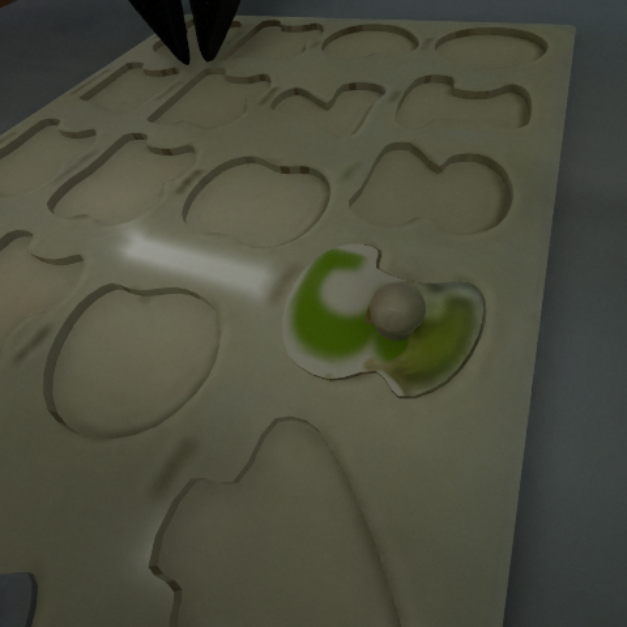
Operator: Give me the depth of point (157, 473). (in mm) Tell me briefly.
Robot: Estimated at 68 mm.
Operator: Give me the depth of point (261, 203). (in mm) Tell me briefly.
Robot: Estimated at 111 mm.
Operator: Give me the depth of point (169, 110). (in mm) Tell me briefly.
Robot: Estimated at 152 mm.
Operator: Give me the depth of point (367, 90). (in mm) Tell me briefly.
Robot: Estimated at 141 mm.
